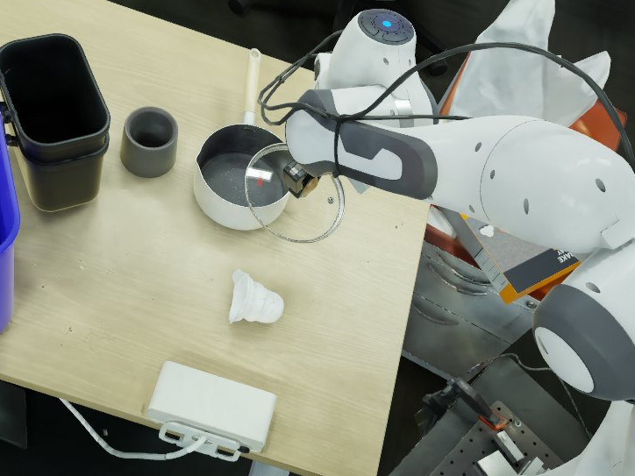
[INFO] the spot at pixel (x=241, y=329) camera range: 1.4 m
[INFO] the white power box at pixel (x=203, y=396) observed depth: 1.2 m
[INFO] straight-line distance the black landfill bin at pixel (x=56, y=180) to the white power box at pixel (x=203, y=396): 0.4 m
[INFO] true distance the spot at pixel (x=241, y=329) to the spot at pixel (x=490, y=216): 0.6 m
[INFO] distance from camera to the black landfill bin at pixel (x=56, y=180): 1.3 m
